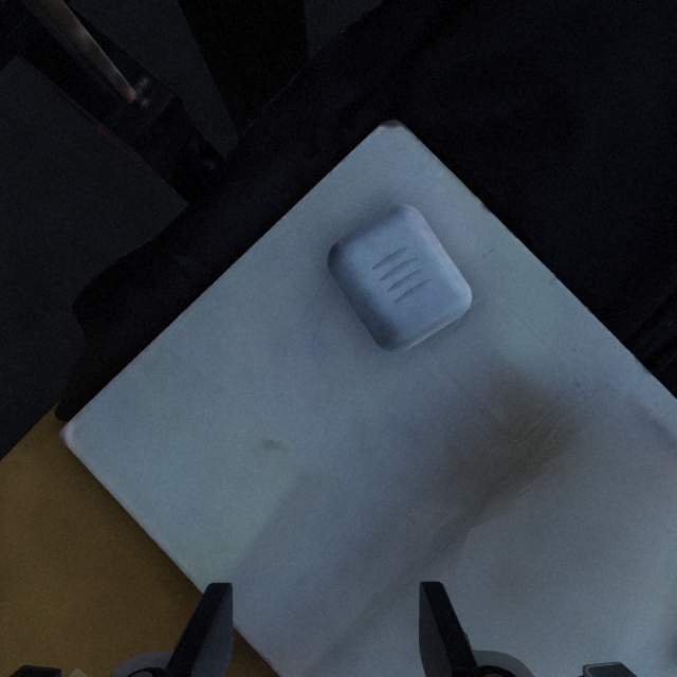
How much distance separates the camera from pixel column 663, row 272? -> 7.2 inches
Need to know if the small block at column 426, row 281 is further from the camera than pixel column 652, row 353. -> no
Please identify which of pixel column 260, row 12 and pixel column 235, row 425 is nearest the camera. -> pixel column 235, row 425
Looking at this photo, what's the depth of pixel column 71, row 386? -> 7.2 inches
